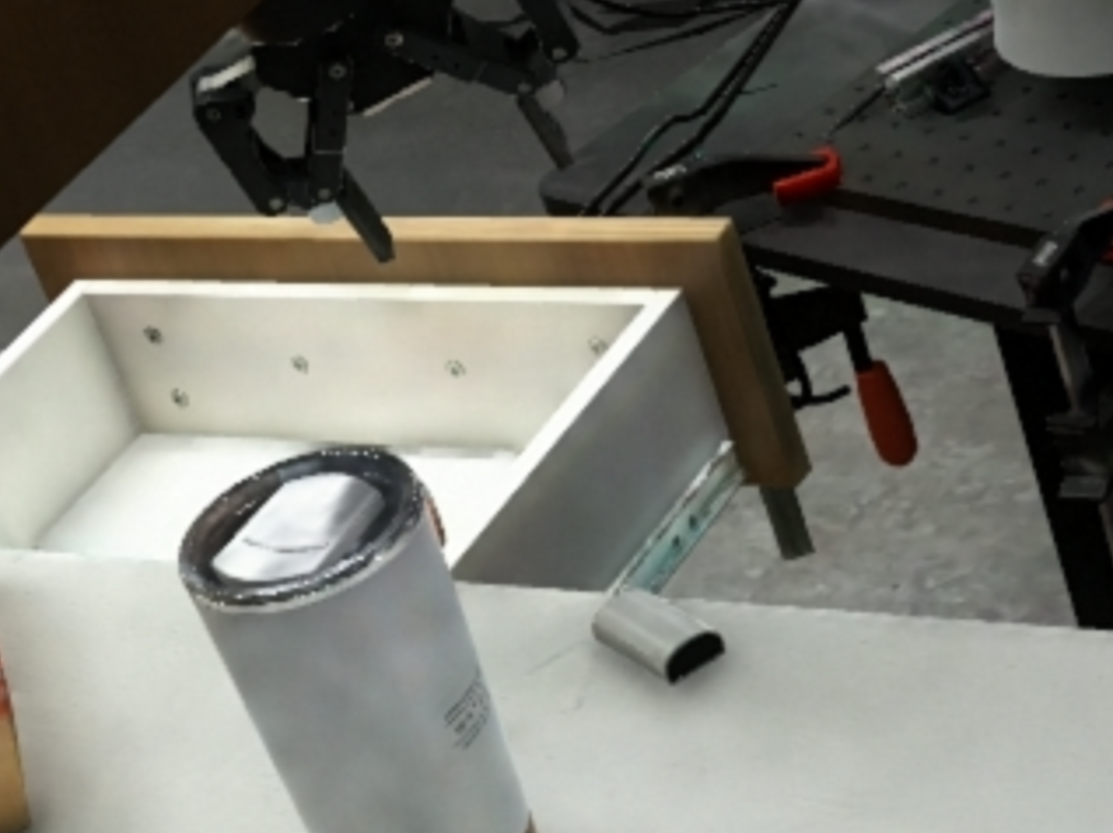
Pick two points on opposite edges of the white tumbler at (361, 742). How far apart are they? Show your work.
Actual size ~ 8.0 cm
Endpoints: (277, 772), (492, 697)
Size in pixels = sqrt((492 - 277)**2 + (772 - 697)**2) = 228 px
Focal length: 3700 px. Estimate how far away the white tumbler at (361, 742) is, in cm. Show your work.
Distance = focal length * actual size / size in pixels = 3700 * 8.0 / 228 = 129.8 cm
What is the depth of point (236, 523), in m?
1.29
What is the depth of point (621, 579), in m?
1.78
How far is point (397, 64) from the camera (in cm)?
140.3
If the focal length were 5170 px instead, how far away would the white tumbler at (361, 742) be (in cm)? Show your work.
Distance = focal length * actual size / size in pixels = 5170 * 8.0 / 228 = 181.4 cm
